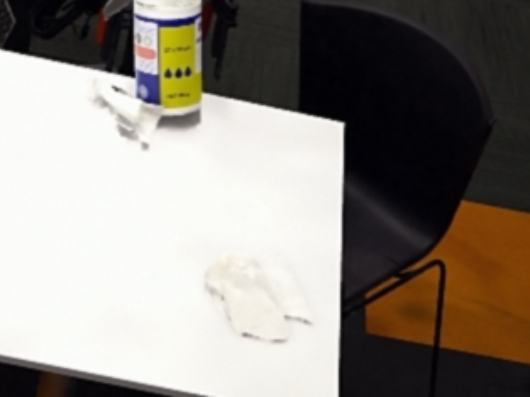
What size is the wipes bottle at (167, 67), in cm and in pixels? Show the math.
Physical size ≈ 18.0 cm
Opposite edges: (167, 6), (167, 114)
Apparent size = 114 − 6 = 108 px
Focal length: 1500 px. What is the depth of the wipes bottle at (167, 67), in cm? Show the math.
Distance from the camera = focal length × physical size / apparent size = 1500 × 18.0 / 108 = 250.0 cm
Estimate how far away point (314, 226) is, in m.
2.322
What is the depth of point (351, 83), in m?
2.895
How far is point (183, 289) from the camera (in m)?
2.125
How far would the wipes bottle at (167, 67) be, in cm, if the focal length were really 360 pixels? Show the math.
Distance from the camera = focal length × physical size / apparent size = 360 × 18.0 / 108 = 60.0 cm
